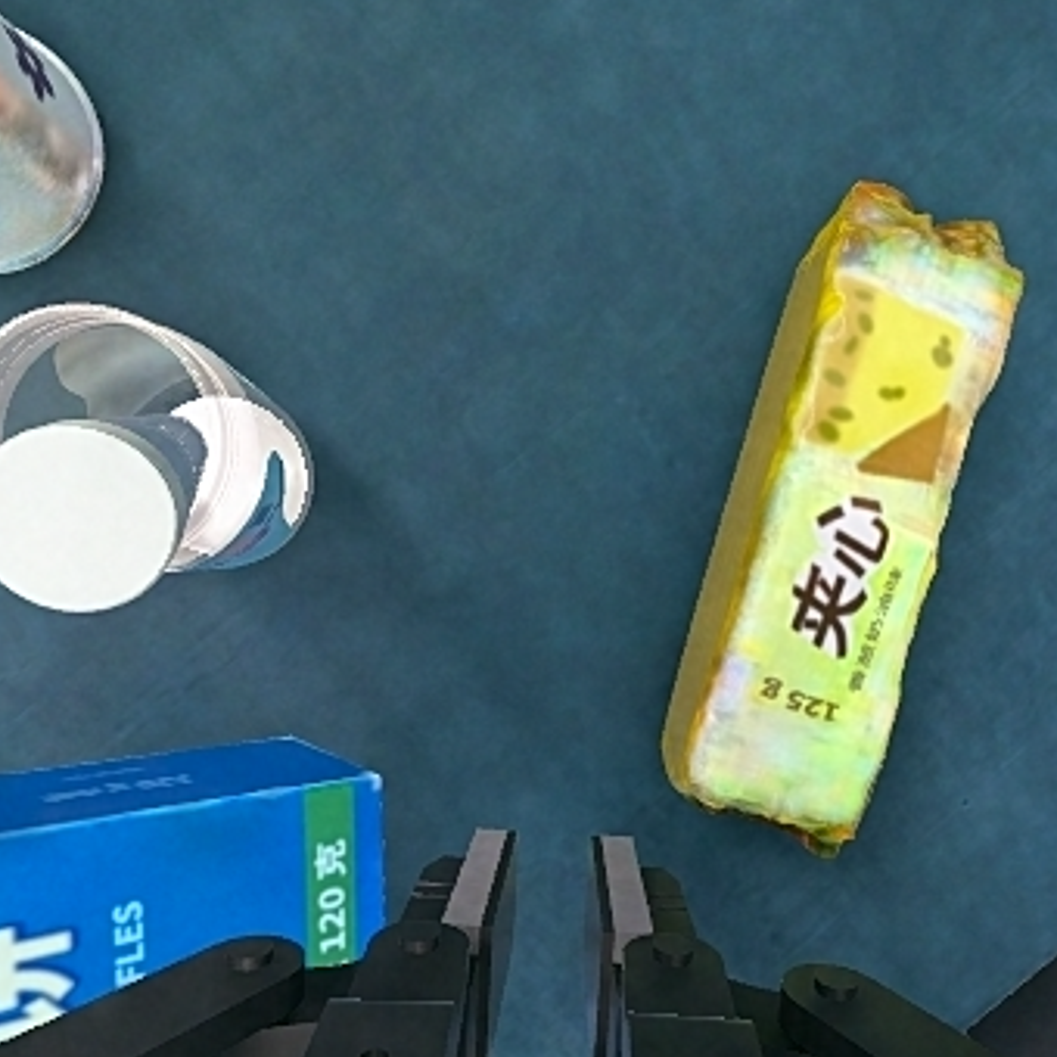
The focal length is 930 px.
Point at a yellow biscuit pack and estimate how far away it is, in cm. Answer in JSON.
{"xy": [797, 592], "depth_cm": 27.6}
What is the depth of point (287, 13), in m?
0.293
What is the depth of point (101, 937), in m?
0.171
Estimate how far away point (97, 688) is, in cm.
30.4
